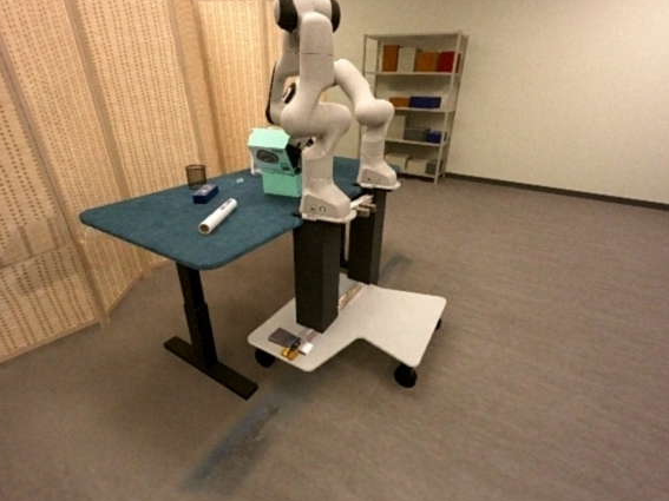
What's the 3D distance the spot at <12, 384> to the spot at <391, 428>?
Answer:
1.61m
Range to the spot at <402, 228>?
Answer:
3.02m
How far is it from the spot at <402, 228> over to the spot at <340, 61>?
Answer:
1.80m
Find the distance between the spot at <391, 428> and the camera.
Answer:
1.26m
